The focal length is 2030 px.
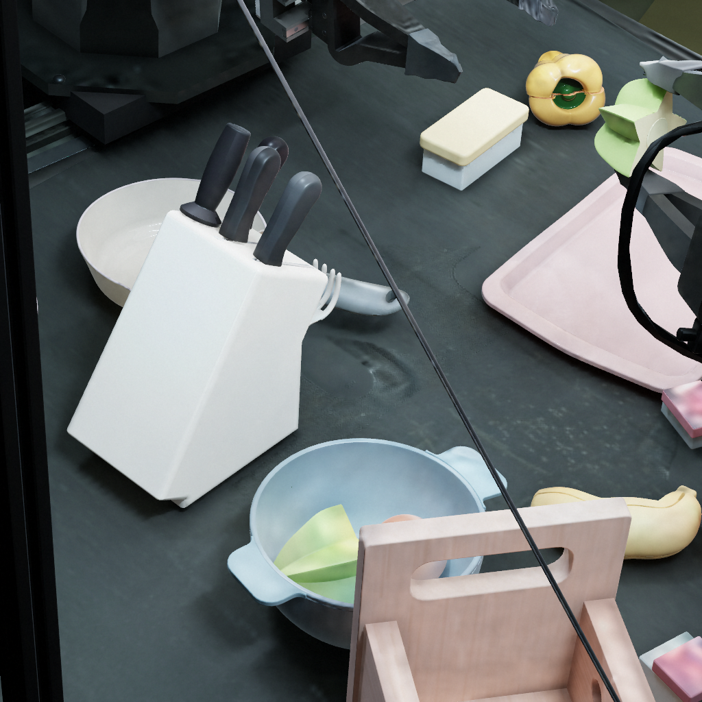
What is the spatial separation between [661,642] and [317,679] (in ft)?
0.59

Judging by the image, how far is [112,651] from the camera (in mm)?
1020

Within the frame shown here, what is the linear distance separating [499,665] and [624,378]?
0.26 m

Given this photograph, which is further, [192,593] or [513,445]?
[513,445]

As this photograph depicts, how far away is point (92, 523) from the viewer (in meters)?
1.09

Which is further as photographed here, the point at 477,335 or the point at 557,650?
the point at 477,335

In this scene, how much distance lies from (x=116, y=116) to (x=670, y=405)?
41.4 cm

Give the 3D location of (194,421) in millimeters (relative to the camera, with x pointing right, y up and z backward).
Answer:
(-82, -37, -1060)

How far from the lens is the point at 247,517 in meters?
1.10

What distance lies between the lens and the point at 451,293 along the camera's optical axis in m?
1.25

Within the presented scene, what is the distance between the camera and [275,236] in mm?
1046

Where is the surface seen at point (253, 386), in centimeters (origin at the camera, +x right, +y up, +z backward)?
(-5.2, -1.9, -108.5)

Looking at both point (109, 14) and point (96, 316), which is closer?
point (96, 316)

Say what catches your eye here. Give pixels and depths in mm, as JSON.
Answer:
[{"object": "yellow orange bell pepper", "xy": [560, 113], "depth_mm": 1375}, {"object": "white box", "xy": [230, 321], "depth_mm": 1048}, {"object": "toy kitchen knife", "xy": [241, 211], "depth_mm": 1061}]

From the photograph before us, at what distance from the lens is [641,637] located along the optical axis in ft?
3.43

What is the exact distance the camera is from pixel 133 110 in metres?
1.33

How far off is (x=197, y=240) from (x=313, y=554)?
0.18 m

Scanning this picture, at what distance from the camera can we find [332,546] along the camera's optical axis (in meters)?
1.02
